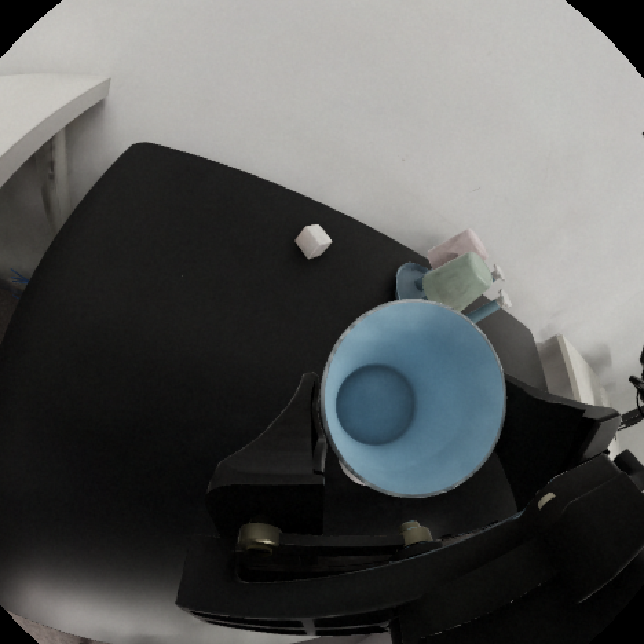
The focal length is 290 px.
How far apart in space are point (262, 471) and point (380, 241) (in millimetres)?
492

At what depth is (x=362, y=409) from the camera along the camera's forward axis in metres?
0.17

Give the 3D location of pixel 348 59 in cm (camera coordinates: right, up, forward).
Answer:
(3.6, 32.9, 25.3)

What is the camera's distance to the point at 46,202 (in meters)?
0.29

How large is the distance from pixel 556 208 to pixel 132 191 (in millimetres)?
727

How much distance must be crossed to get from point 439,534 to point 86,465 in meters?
0.40

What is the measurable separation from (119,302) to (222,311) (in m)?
0.10

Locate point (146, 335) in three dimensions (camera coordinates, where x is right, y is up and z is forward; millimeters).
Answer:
(-156, -11, 222)

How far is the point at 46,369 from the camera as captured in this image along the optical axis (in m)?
0.16

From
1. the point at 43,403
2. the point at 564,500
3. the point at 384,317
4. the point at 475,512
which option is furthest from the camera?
the point at 475,512

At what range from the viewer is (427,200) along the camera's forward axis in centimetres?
44.5

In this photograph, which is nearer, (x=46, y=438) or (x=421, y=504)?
(x=46, y=438)

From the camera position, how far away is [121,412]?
0.601 feet

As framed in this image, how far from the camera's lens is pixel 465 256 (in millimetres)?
339

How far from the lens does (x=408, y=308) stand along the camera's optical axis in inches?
4.44

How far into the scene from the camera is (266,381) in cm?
26.6

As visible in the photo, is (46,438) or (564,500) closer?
(564,500)
